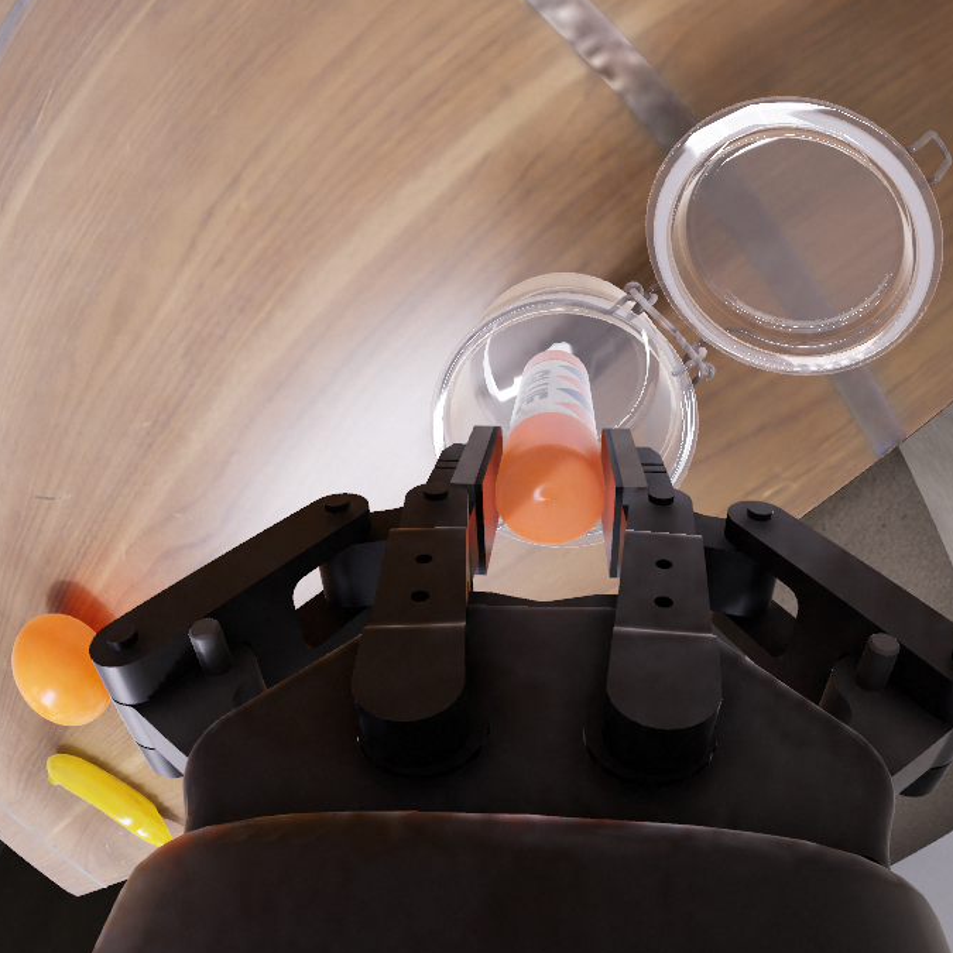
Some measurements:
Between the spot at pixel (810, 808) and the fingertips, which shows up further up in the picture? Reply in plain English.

In the picture, the fingertips appear further up.

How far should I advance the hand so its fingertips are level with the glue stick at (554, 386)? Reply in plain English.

The approach-axis offset between the TCP and the glue stick at (554, 386) is 4.0 cm.

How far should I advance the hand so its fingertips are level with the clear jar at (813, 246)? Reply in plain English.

The approach-axis offset between the TCP and the clear jar at (813, 246) is 2.4 cm.

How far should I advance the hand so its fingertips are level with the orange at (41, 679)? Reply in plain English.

The approach-axis offset between the TCP and the orange at (41, 679) is 4.1 cm.

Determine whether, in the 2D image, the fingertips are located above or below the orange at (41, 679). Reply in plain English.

The fingertips appear above the orange at (41, 679) in the 2D image.

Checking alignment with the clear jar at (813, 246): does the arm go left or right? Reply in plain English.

To bring the tool in line with the clear jar at (813, 246), nudge it right.

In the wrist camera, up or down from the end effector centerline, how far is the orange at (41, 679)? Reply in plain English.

Seen from the wrist camera, the orange at (41, 679) sits off the gripper axis vertically, at 16.1 cm down.

